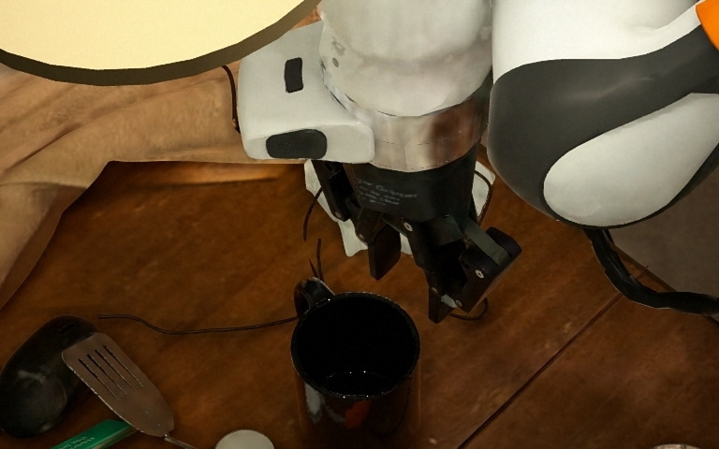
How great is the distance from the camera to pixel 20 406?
124.6 cm

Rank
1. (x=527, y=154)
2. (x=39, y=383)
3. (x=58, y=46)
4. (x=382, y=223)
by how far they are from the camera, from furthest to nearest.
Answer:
(x=39, y=383)
(x=382, y=223)
(x=527, y=154)
(x=58, y=46)

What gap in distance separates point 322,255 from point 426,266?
31.4 centimetres

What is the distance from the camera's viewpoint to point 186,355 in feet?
4.248

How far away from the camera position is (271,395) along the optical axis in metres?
1.274

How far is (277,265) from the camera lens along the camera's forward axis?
1.338 meters

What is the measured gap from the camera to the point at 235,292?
132.5 cm

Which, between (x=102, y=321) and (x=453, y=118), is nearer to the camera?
(x=453, y=118)

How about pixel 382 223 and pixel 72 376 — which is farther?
pixel 72 376

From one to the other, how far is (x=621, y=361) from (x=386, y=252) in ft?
0.848

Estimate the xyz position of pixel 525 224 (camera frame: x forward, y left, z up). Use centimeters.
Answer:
(135.2, -12.2, 0.0)

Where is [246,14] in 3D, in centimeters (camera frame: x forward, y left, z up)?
(21.5, 1.3, 2.4)

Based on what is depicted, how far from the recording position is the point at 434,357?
50.70 inches

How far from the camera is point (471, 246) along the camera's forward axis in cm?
100.8

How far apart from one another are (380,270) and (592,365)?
9.36 inches

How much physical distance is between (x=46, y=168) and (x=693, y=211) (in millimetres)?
1162

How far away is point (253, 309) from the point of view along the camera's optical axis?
51.81 inches
